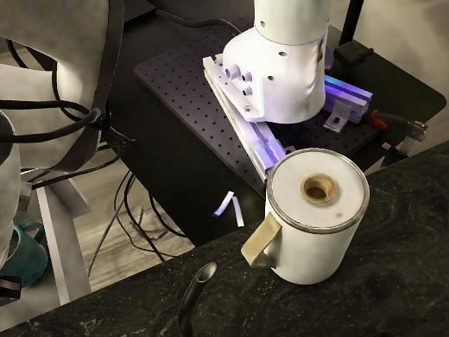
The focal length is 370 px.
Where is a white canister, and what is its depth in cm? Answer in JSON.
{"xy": [295, 256], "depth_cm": 35.5}
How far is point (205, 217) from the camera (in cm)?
60.2
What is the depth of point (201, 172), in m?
0.65
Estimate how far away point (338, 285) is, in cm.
41.6
